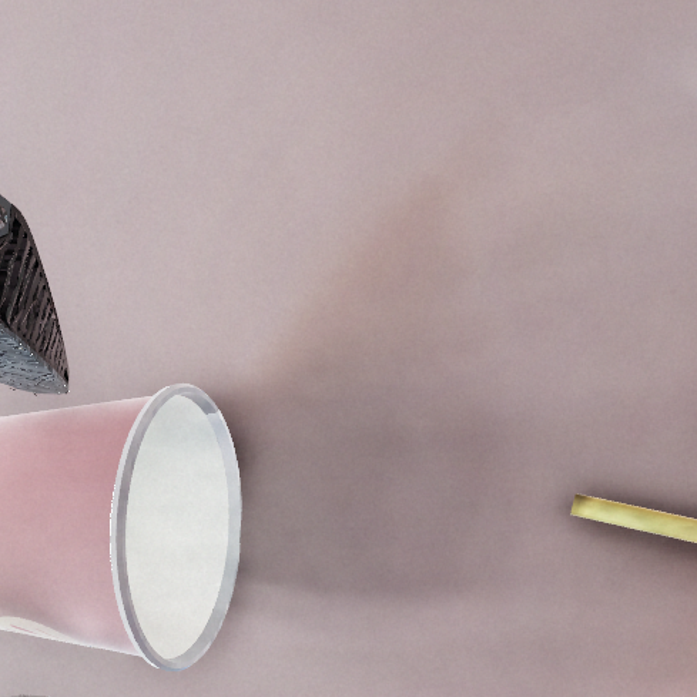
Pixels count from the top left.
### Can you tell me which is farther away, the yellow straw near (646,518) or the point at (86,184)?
The point at (86,184)

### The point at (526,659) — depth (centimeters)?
Around 19.9 cm

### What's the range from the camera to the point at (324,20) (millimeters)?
Around 259 mm

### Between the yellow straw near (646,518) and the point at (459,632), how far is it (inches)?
Around 2.3 in

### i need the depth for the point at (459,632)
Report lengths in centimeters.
Around 20.4 cm

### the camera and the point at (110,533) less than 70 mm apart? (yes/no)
No

